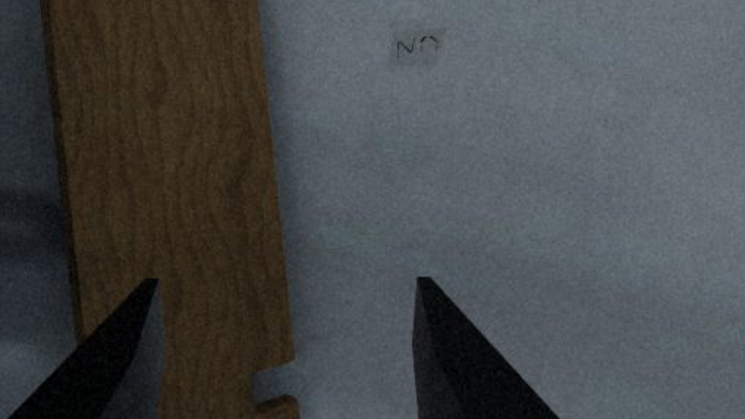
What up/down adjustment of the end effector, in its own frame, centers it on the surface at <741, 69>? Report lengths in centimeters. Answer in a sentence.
Move 8.3 cm down.
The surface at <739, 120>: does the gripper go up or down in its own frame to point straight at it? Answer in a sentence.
Move the gripper down.
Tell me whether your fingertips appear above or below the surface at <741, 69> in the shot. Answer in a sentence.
The fingertips appear below the surface at <741, 69> in the shot.
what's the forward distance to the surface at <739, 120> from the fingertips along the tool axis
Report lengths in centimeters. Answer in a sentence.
It's 22.0 cm.
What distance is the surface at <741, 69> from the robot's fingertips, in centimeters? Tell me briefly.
Roughly 30.0 cm.
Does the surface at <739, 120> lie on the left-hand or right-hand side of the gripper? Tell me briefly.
Easy: right.
